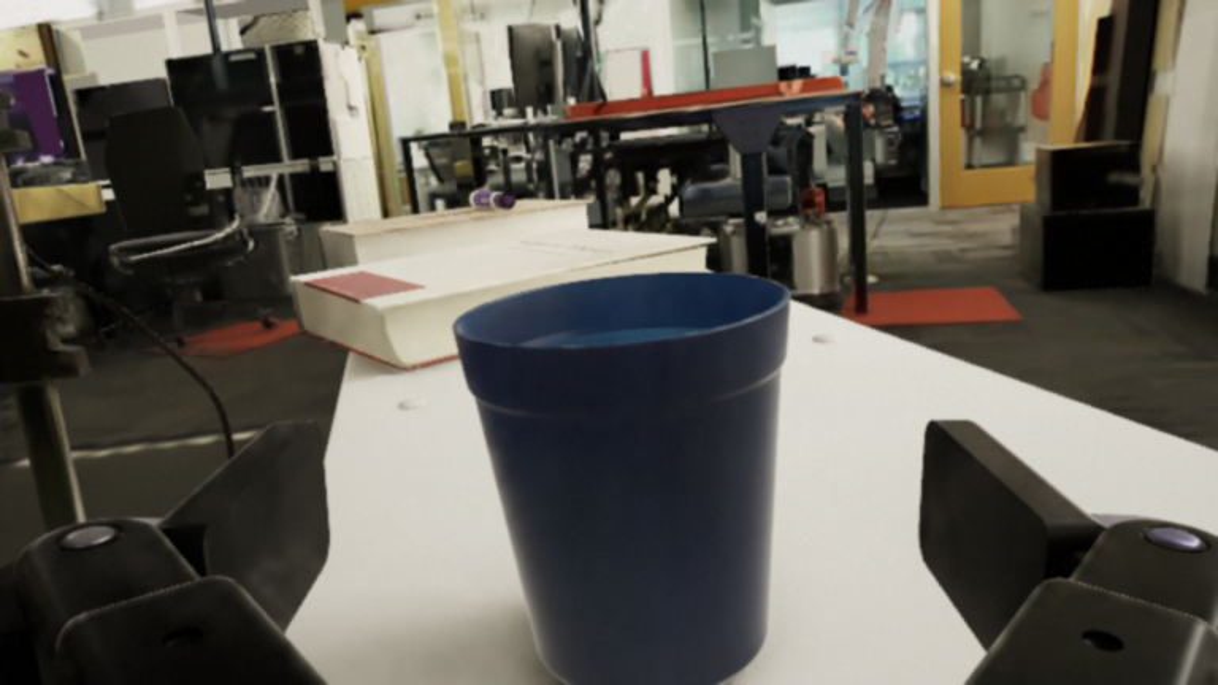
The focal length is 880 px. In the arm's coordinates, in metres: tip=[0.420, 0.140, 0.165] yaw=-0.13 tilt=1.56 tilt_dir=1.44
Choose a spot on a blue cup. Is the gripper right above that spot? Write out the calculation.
Blue cup: at (685, 441)
Spot straight below the gripper: below the picture
Error right in the picture ≈ 0.011 m
Error up in the picture ≈ 0.029 m
Picture right, in the arm's axes = (cos(yaw), sin(yaw)) = (cos(-0.13), sin(-0.13)) = (0.992, -0.130)
Picture up, in the arm's axes = (-sin(yaw), cos(yaw)) = (0.130, 0.992)
Move = error right · picture right + error up · picture up = 0.011 · (0.992, -0.130) + 0.029 · (0.130, 0.992) = (0.015, 0.027) m
Goal = tip + move = (0.420, 0.140) + (0.015, 0.027) = (0.435, 0.167) m
Length of the move = √(0.015² + 0.027²) = 0.031 m
Lined up (within 0.02 m)? 0.031 ≥ 0.02, so no
